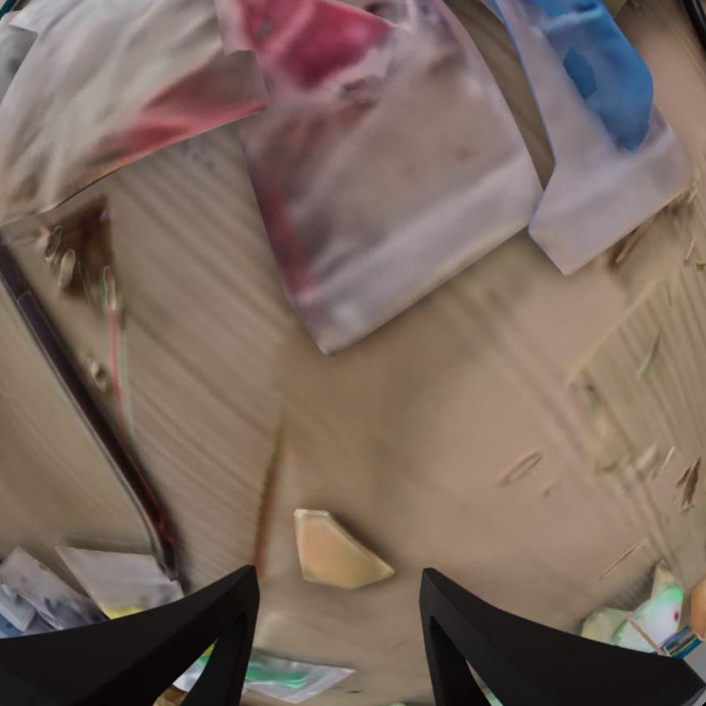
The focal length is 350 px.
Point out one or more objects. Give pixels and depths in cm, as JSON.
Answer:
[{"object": "clear plastic bag", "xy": [412, 95], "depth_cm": 4.7}, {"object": "small plastic bag", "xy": [263, 675], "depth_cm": 11.4}]

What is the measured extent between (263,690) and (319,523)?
0.540ft

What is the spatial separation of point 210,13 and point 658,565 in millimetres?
256

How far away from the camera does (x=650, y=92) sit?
37mm

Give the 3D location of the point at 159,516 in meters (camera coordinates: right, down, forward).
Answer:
(-0.058, 0.050, 0.086)

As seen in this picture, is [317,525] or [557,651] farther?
[317,525]

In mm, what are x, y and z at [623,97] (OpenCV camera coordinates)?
(52, -48, 39)

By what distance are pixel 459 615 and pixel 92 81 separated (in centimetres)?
11.7

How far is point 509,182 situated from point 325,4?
46mm

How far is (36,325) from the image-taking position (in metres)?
0.07

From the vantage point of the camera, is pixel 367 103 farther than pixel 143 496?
No

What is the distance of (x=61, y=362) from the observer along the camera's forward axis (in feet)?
0.23

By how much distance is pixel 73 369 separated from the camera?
7.2 cm

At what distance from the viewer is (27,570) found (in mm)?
95

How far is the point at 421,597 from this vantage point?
82mm

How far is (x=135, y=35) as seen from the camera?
0.03 meters

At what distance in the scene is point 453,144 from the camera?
2.09 inches

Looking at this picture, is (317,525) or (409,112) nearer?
(409,112)
